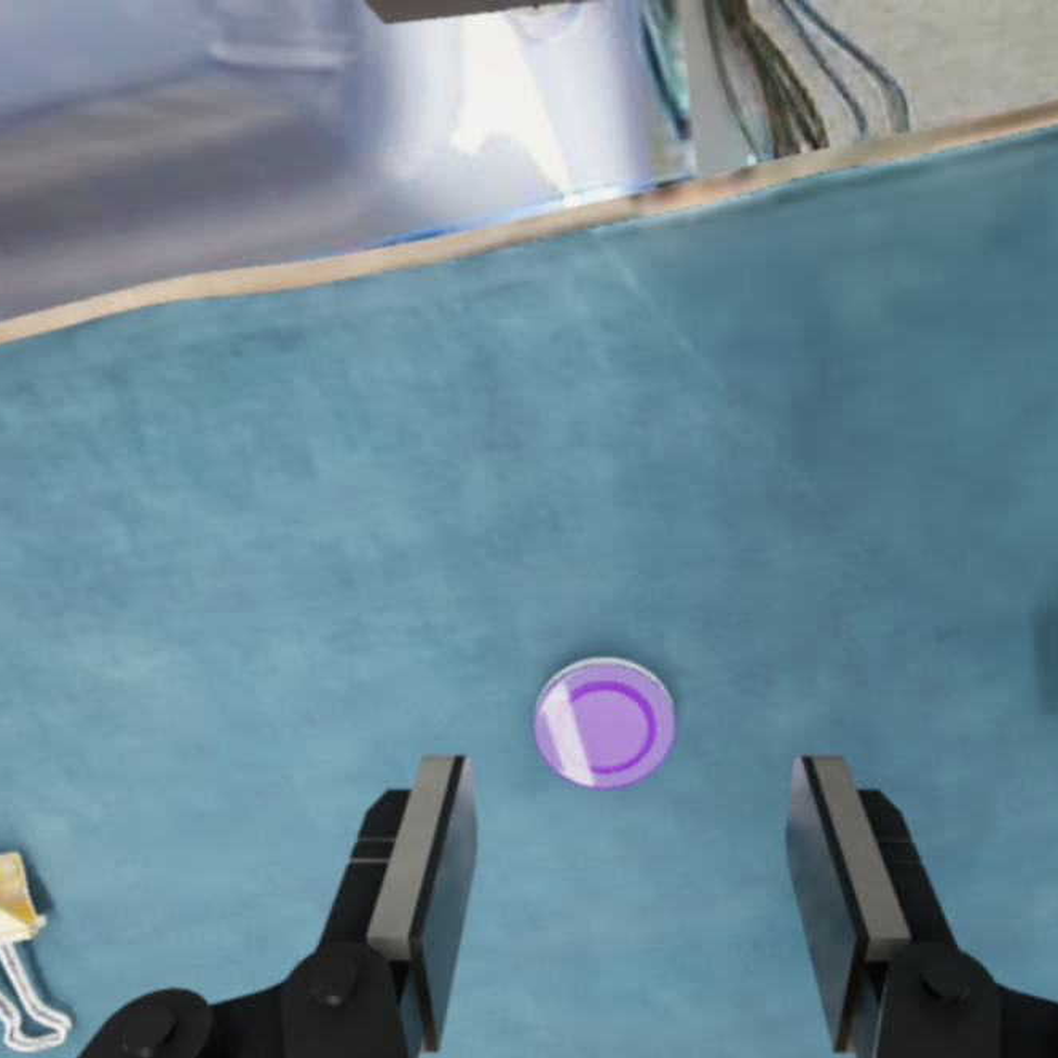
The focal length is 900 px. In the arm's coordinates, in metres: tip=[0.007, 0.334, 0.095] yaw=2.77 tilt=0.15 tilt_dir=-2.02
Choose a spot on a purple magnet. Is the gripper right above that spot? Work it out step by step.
Purple magnet: pixel (623, 742)
Going straight down, the gripper lands at: (624, 676)
Error right in the picture ≈ 0.000 m
Error up in the picture ≈ -0.016 m
Picture right, in the arm's axes = (cos(yaw), sin(yaw)) = (cos(2.77), sin(2.77)) = (-0.932, 0.363)
Picture up, in the arm's axes = (-sin(yaw), cos(yaw)) = (-0.363, -0.932)
Move = error right × picture right + error up × picture up = 0.000 × (-0.932, 0.363) + (-0.016) × (-0.363, -0.932) = (0.006, 0.015) m
Target = tip + move = (0.007, 0.334) + (0.006, 0.015) = (0.013, 0.349) m
Length of the move = √(0.006² + 0.015²) = 0.016 m
Lined up (within 0.02 m)? 0.016 < 0.02, so yes
